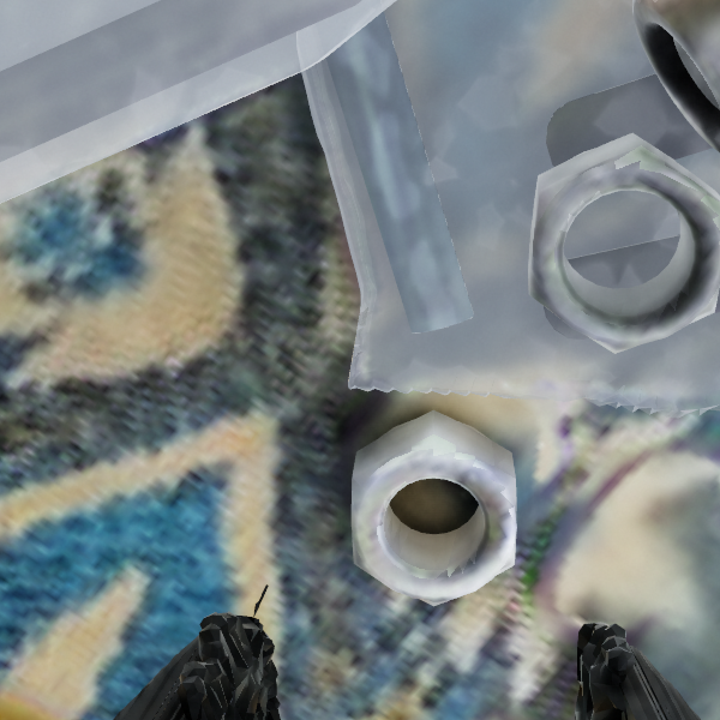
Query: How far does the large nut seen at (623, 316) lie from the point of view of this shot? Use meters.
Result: 0.10 m
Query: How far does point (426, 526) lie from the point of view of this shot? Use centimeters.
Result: 12 cm
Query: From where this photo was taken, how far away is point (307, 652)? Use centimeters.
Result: 13 cm
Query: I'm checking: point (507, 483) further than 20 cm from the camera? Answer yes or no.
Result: no
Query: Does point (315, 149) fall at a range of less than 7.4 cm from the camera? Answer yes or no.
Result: no
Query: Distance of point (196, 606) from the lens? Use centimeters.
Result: 13 cm
